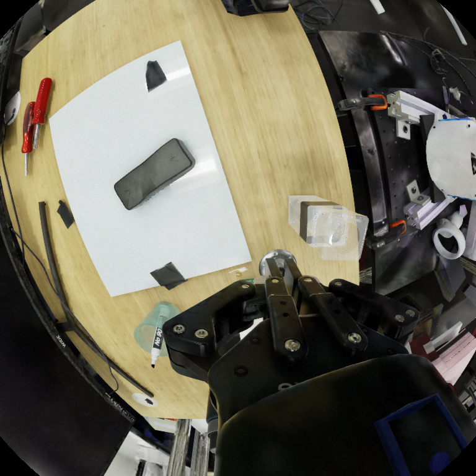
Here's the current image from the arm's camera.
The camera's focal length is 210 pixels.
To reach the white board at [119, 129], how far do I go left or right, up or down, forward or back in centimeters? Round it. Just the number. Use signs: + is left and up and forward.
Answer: 23, 16, 16
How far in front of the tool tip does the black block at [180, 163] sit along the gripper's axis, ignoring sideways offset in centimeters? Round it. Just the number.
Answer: 13
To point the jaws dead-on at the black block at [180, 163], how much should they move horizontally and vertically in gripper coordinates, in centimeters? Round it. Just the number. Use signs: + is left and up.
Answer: 11, 9
